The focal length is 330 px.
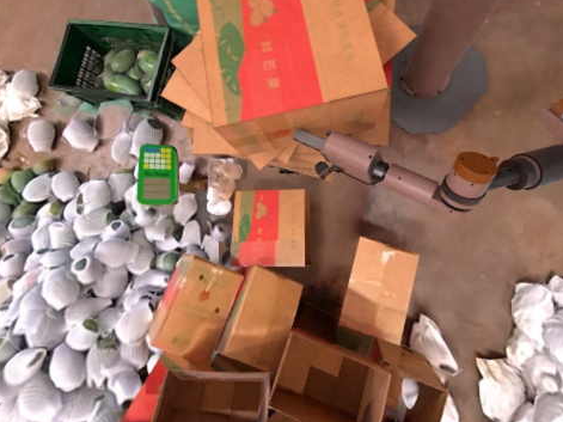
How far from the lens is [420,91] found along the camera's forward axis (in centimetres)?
137.8

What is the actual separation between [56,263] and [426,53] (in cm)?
174.7

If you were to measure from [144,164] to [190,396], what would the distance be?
2.765 feet

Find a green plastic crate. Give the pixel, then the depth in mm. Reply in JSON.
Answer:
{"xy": [67, 53], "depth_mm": 1476}

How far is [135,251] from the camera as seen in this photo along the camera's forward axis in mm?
1490

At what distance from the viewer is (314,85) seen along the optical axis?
0.537 m

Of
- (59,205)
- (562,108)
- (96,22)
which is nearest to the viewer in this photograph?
(562,108)

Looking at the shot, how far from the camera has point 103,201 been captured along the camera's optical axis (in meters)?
1.569

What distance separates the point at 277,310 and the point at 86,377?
775 mm

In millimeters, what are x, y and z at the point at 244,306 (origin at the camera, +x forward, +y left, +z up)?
(1158, 122, -304)

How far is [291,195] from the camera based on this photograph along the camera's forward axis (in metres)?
1.327

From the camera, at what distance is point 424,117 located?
1410mm

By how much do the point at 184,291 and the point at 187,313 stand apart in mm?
74

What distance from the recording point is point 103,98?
4.923 feet

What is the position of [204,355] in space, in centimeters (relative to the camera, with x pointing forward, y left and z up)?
(118.6, 25.5, -46.8)

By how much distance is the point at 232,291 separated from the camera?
1.238 meters

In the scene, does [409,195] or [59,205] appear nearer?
[409,195]

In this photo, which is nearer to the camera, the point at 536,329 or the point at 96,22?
the point at 536,329
